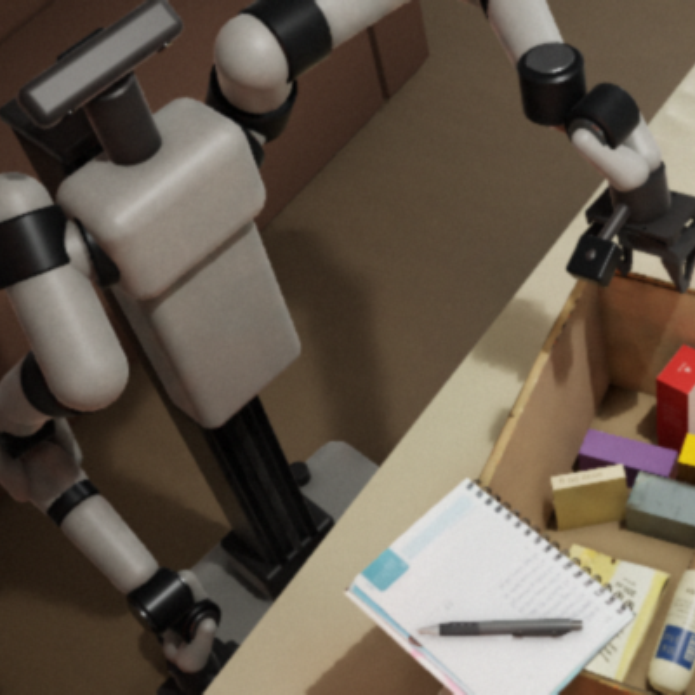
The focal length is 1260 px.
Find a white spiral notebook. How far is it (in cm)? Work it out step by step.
Pixel: (454, 555)
Edges: (410, 527), (575, 677)
Span in the image = √((575 - 410)² + (677 - 527)²) = 223 px
Actual span ≈ 21.7 cm
Distance = focal length · actual span / span in the image = 1260 · 21.7 / 223 = 122.6 cm
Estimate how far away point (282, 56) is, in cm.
128.8
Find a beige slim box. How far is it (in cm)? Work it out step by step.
Pixel: (569, 494)
Edges: (554, 504), (627, 491)
Span in the image = √((627 - 554)² + (504 - 491)²) = 74 px
Actual span ≈ 8.3 cm
Distance = focal length · actual span / span in the image = 1260 · 8.3 / 74 = 141.3 cm
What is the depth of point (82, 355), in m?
1.278
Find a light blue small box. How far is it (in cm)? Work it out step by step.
Pixel: (676, 511)
Edges: (670, 541), (685, 483)
Span in the image = √((685 - 670)² + (541 - 483)²) = 60 px
Actual span ≈ 7.0 cm
Distance = focal length · actual span / span in the image = 1260 · 7.0 / 60 = 147.0 cm
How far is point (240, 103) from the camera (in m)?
1.345
